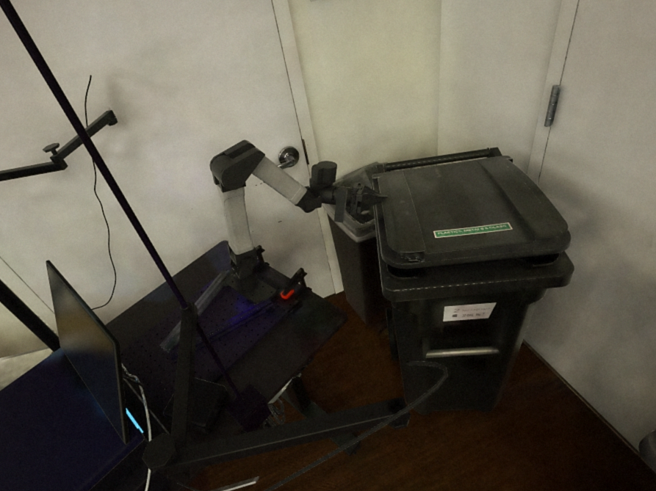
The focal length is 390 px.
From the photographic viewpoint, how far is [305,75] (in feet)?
4.81

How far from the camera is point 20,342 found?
161.6 cm

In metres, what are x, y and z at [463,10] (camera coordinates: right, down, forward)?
(0.480, -0.839, 1.427)

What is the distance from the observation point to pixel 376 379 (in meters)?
1.77

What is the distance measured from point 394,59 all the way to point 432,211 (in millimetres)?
797

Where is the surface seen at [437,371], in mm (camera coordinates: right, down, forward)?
(392, 456, 1420)

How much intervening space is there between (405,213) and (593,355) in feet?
3.14

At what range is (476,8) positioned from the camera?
1.37m

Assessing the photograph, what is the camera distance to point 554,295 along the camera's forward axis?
1.51 metres

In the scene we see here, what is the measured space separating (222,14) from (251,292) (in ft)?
2.92

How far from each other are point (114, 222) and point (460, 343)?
52.88 inches

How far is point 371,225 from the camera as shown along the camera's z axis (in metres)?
1.49

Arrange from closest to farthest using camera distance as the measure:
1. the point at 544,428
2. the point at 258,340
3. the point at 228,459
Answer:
1. the point at 228,459
2. the point at 258,340
3. the point at 544,428

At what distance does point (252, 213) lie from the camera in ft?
5.56

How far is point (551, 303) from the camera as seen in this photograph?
60.79 inches

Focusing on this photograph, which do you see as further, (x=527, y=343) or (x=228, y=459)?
(x=527, y=343)

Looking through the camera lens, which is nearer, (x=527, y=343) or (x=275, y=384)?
(x=275, y=384)
